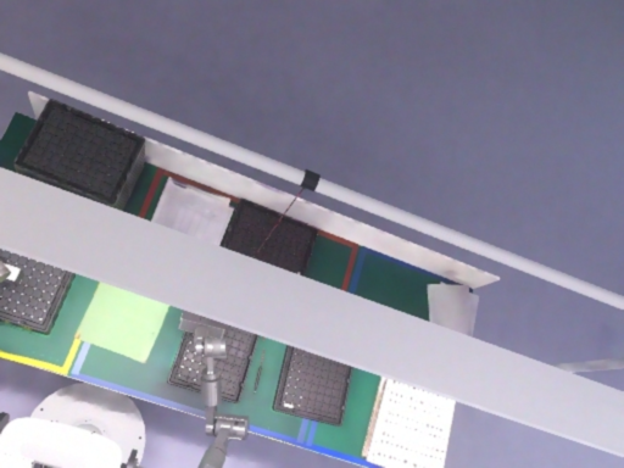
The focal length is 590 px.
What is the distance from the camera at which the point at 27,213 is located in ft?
3.324

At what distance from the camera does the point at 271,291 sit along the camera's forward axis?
3.603 ft

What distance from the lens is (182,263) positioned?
1.065 meters

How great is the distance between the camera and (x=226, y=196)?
2.545 metres

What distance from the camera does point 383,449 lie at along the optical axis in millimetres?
2355

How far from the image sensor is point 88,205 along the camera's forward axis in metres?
1.046

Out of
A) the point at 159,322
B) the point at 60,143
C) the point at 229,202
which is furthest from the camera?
the point at 229,202

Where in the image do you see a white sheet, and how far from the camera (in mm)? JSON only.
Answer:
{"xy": [217, 196], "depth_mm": 2514}

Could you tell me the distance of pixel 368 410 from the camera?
8.110 ft

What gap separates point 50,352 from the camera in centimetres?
218.9

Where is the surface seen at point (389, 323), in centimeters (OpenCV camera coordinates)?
(15.0, 17.4, 114.8)

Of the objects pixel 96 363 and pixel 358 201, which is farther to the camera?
pixel 96 363

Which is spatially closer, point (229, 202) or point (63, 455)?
point (63, 455)

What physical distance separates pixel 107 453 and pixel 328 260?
1276 mm

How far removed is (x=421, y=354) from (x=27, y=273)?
1.596 m

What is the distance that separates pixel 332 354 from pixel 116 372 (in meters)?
1.407

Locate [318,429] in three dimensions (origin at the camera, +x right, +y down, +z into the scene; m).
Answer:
(0.027, 0.790, 2.392)

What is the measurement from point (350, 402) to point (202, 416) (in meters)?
0.606
